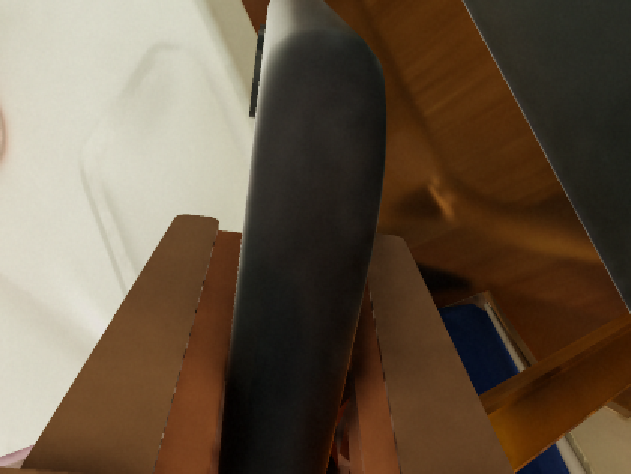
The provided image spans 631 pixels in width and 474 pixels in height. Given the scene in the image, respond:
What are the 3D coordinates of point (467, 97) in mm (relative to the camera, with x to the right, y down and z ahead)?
(118, -109, 506)

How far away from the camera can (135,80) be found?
0.669 ft

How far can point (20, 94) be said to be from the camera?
0.27 meters

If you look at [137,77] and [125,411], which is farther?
[137,77]

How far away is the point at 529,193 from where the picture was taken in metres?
0.49

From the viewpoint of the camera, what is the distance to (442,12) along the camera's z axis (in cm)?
50.5

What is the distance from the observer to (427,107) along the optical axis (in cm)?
53.3

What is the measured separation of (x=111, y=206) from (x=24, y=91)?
79 millimetres

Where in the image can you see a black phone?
(323, 140)

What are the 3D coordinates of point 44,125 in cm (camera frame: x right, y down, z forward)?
(-11.2, -4.6, 26.0)

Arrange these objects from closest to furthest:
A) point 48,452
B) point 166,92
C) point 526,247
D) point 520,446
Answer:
point 48,452, point 166,92, point 520,446, point 526,247

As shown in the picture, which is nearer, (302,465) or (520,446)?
(302,465)

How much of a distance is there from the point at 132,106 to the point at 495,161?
0.35m

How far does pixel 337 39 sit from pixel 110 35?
191 mm

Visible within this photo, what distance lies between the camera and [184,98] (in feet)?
0.61

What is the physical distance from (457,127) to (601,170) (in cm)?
41.2

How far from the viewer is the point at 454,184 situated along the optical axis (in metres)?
0.53

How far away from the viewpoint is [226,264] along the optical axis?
56 mm
